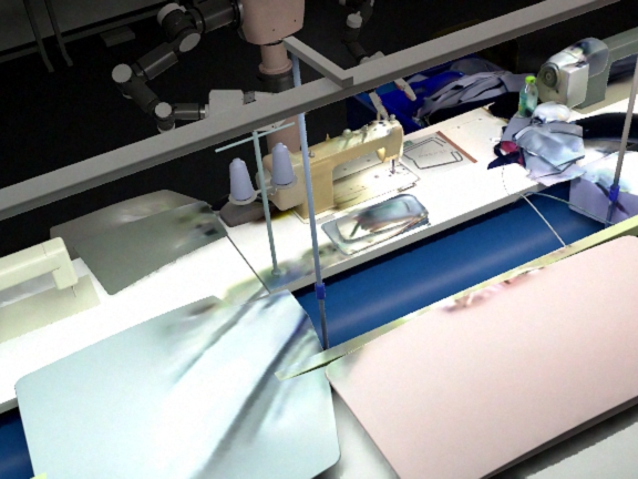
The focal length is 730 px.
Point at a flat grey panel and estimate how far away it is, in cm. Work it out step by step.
Location: (119, 264)
Edge pixels: (91, 271), (211, 208)
Span in pixels = √((211 − 91)² + (271 − 208)²) = 136 px
Actual span ≈ 49.7 cm
Distance = focal length × actual span / span in pixels = 730 × 49.7 / 136 = 266.8 cm
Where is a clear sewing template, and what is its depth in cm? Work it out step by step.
Location: (419, 158)
Edge pixels: (404, 163), (459, 146)
Span in pixels = √((459 − 404)² + (163 − 146)²) = 58 px
Actual span ≈ 22.5 cm
Distance = focal length × actual span / span in pixels = 730 × 22.5 / 58 = 283.2 cm
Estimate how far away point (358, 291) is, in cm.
246.5
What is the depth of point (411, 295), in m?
2.492
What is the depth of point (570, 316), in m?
1.969
